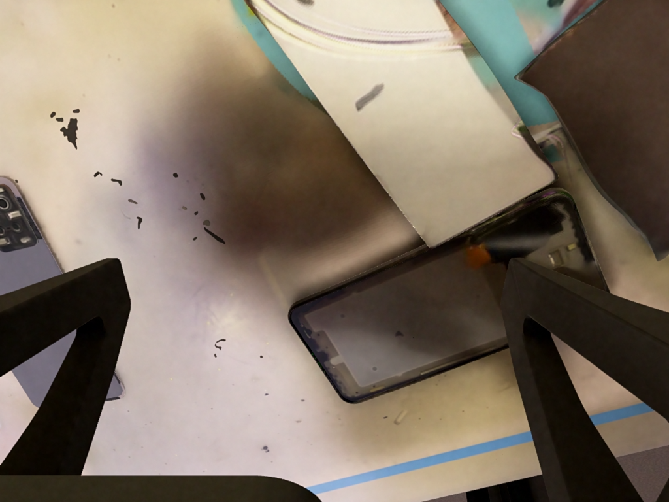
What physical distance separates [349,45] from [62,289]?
187 millimetres

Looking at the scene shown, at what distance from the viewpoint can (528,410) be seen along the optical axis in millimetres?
110

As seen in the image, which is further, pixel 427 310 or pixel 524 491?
pixel 524 491

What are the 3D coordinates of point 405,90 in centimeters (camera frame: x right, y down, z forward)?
(3.3, -7.5, 24.7)

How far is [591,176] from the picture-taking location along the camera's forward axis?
255 millimetres

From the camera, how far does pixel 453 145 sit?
0.254 metres

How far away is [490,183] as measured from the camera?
0.259 m

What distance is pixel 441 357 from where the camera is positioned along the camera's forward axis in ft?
1.011

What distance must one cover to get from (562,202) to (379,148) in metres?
0.095

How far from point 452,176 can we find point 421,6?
3.09 inches

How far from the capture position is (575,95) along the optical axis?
23.8cm

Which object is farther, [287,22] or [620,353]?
[287,22]

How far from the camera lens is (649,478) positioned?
4.165 ft

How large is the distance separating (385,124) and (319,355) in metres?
0.142

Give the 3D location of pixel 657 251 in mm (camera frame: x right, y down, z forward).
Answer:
(159, 0, 260)

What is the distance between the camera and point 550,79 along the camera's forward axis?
23.7 cm

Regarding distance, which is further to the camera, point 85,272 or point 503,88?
point 503,88
